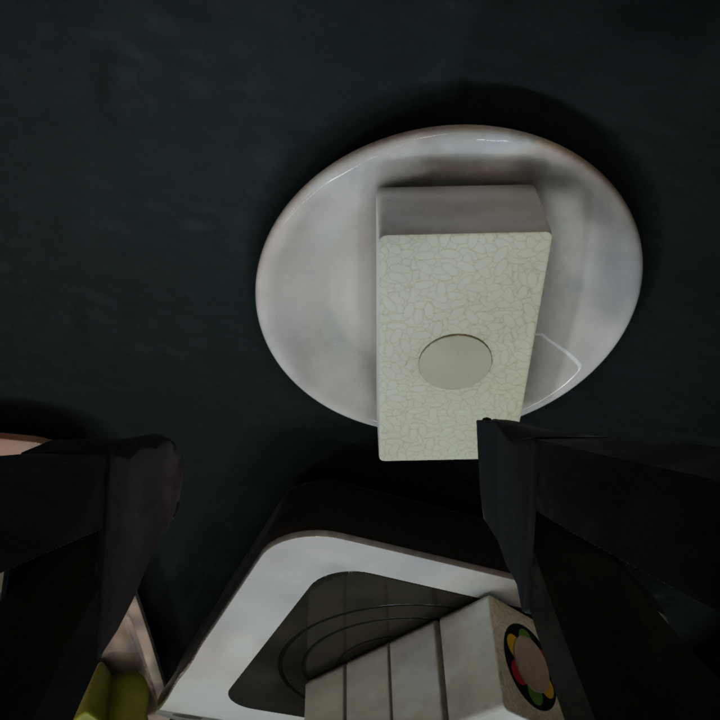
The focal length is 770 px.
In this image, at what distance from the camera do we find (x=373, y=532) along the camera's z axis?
240 millimetres

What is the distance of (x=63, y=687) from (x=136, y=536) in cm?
2.5

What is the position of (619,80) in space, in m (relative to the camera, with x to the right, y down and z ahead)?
(0.058, -0.062, 0.172)

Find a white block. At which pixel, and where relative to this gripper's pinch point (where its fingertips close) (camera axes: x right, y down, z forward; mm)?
(454, 300), offset (27, -28, 45)

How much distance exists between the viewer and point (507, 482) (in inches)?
4.33

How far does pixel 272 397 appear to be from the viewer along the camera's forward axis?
0.241 meters

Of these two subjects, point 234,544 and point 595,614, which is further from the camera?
point 234,544

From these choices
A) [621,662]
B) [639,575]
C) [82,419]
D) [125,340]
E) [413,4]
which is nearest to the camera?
[621,662]

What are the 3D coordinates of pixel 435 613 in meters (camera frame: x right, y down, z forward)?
(0.026, 0.087, 0.264)

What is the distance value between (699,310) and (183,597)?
0.755 ft

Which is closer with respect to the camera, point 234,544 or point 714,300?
point 714,300

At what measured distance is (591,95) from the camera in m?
0.174

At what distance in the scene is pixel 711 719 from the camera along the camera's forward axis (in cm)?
8.1

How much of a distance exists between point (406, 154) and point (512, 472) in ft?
0.291

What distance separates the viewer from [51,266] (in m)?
0.205

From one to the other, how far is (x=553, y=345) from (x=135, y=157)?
4.77 inches

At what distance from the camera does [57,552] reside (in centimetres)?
10.5

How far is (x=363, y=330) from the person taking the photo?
0.710 ft
